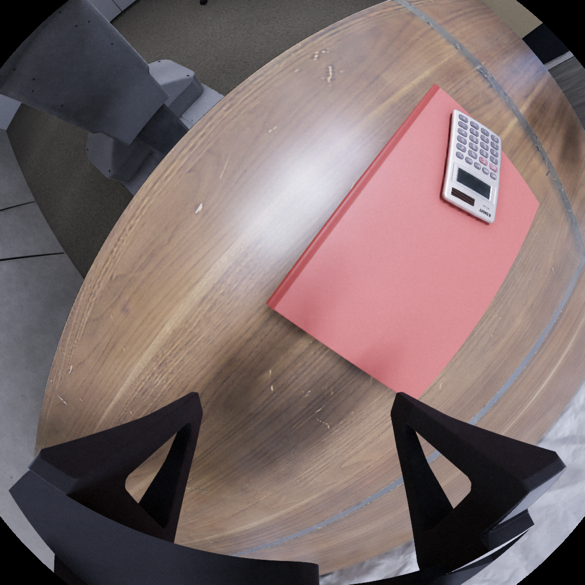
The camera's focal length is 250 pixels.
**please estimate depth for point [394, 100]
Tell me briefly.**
The camera is 7.0 inches from point [394, 100].

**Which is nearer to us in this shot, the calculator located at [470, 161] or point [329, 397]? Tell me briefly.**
The calculator located at [470, 161] is closest.

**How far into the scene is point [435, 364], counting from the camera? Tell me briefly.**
About 7.4 inches from the camera.

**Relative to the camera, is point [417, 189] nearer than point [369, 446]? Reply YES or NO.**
YES

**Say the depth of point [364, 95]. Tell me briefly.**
Approximately 7.0 inches.

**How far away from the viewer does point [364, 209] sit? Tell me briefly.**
Roughly 6.5 inches from the viewpoint.

